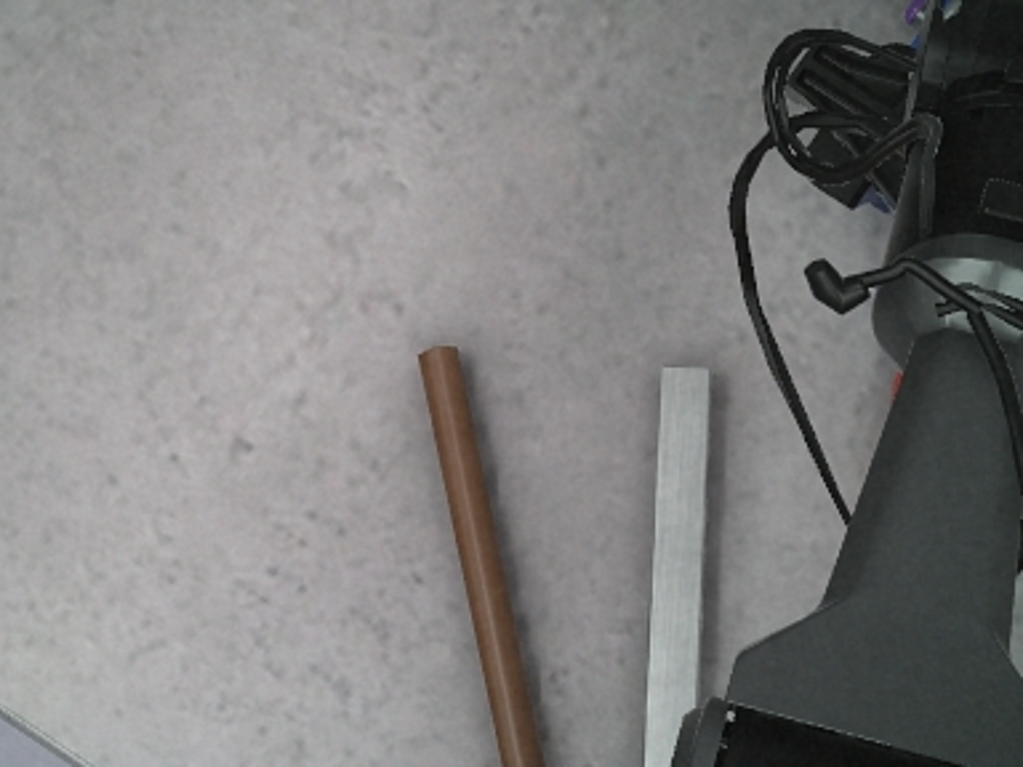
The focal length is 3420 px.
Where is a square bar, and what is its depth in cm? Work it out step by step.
Position in the image: (675, 688)
Edges: (650, 564), (703, 567)
Apparent size = √((703 - 650)² + (567 - 564)²) = 53 px
Physical size ≈ 1.8 cm
Distance from the camera = focal length · physical size / apparent size = 3420 · 1.8 / 53 = 116.2 cm
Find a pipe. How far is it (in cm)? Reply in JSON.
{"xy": [475, 507], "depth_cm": 116.7}
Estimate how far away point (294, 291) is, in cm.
121.0
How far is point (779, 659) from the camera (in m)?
0.82
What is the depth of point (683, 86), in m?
1.23
